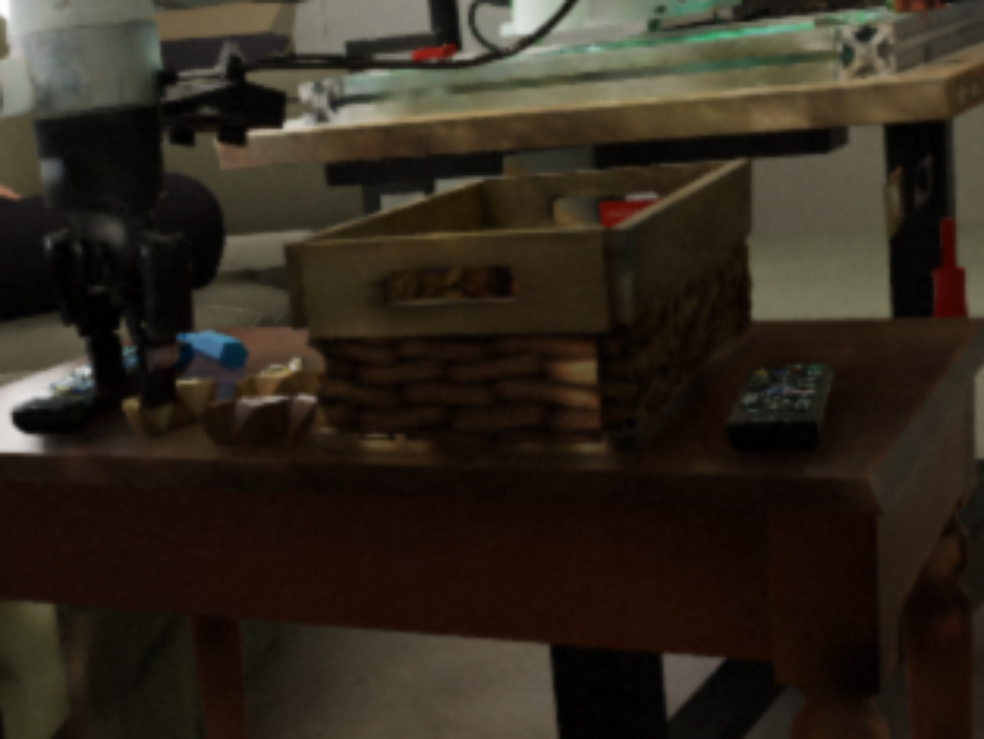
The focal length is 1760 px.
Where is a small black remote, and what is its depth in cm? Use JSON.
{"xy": [796, 391], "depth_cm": 94.0}
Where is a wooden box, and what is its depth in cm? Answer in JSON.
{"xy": [536, 312], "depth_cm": 92.2}
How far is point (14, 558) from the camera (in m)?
1.144
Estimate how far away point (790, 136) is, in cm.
127.6
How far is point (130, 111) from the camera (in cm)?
101.6
